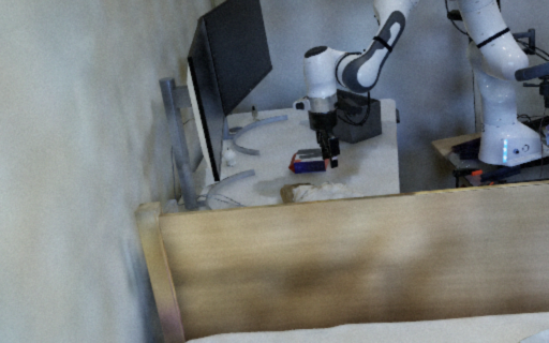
Operator: Is the point at (70, 313) more in the foreground than the monitor at (207, 99)?
Robot: Yes.
Operator: The point at (64, 169) vs the point at (263, 245): is the first one farther from the camera?
Robot: No.
Operator: Determine the additional camera distance of the point at (420, 148) over the point at (150, 199). Measure in meters.
Robot: 1.25 metres.
